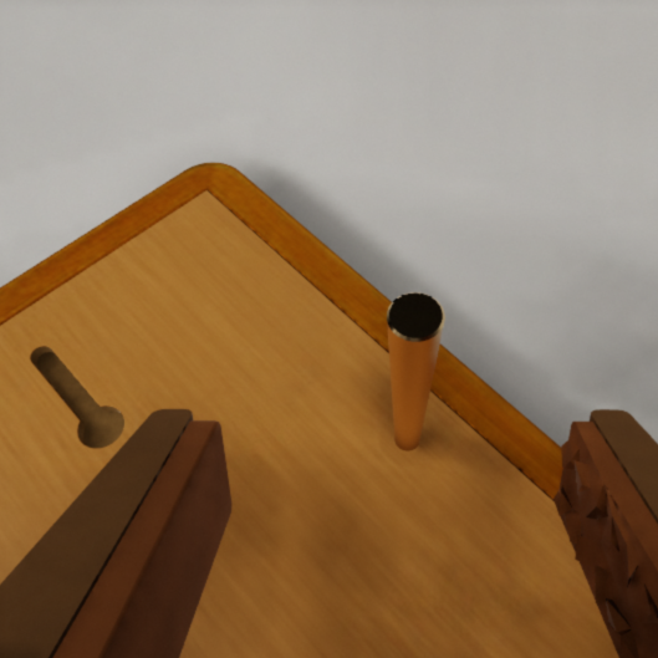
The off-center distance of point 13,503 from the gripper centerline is seven centimetres to the left.
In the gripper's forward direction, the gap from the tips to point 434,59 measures ten centimetres.
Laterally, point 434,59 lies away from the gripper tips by one centimetre to the right.
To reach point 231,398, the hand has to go left.
